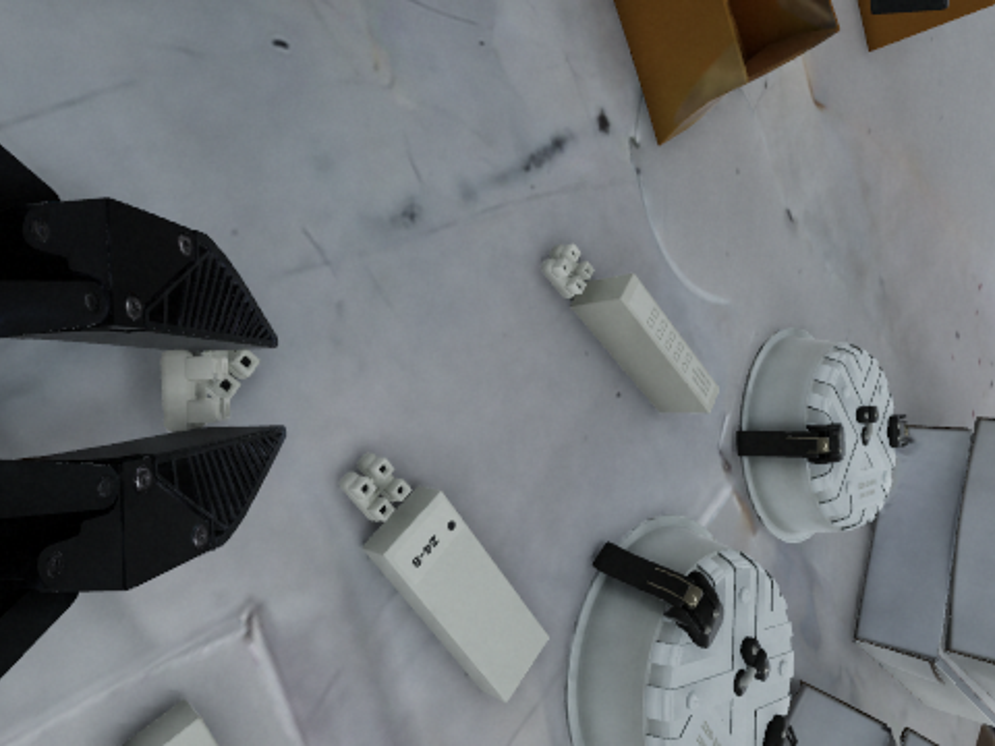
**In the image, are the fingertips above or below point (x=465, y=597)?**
above

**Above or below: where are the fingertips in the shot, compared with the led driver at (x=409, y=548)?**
above

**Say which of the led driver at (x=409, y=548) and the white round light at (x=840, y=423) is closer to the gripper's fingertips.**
the led driver

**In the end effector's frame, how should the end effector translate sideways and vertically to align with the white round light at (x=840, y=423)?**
right: 28.1 cm; down: 2.8 cm

